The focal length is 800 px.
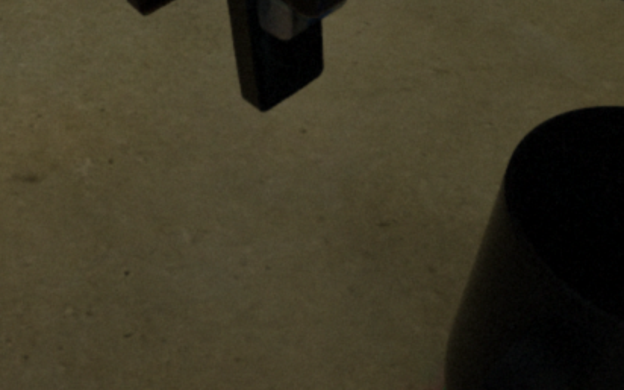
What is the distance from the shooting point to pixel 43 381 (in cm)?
27.5

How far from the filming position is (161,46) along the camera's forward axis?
40.3 cm

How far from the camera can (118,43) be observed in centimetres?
40.2

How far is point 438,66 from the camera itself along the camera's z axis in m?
0.410

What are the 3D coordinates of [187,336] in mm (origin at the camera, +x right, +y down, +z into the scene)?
(-46, 52, 291)

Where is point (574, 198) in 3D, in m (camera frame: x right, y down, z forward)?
(0.085, 0.001, 0.254)

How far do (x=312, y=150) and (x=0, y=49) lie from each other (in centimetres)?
16.2

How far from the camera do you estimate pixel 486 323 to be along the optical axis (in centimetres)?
22.0

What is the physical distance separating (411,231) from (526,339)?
143 millimetres

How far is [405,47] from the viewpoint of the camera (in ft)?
1.371

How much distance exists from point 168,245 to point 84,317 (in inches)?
1.76

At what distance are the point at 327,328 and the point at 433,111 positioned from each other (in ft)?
0.449

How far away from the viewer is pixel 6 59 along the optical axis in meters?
0.387

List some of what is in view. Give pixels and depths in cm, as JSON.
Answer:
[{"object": "black cup", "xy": [603, 257], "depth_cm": 27.0}]

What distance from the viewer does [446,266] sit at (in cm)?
32.2
